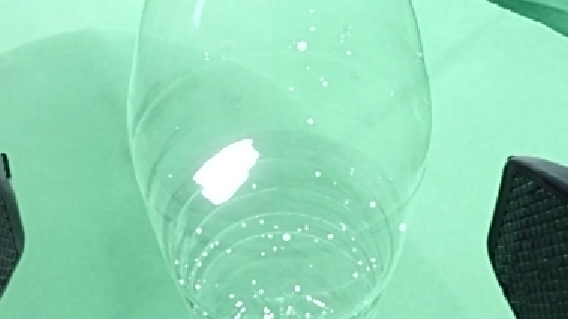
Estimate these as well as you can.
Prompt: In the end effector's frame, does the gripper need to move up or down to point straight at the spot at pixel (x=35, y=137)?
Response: Down.

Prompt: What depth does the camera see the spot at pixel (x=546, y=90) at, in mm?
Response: 283mm.

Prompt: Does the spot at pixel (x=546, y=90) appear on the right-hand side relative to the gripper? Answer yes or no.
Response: Yes.

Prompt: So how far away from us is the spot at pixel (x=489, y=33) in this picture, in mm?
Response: 342mm.

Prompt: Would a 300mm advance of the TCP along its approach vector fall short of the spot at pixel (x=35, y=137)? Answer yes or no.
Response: No.

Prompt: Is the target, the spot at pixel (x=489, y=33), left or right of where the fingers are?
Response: Right.

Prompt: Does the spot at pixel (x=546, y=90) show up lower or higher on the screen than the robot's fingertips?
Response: Higher.

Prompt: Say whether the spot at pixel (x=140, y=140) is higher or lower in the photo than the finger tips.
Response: Higher.

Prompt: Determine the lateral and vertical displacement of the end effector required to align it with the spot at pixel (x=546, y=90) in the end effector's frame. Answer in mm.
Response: Right by 186mm; down by 38mm.

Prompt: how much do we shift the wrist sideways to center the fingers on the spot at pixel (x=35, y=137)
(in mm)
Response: Left by 147mm.

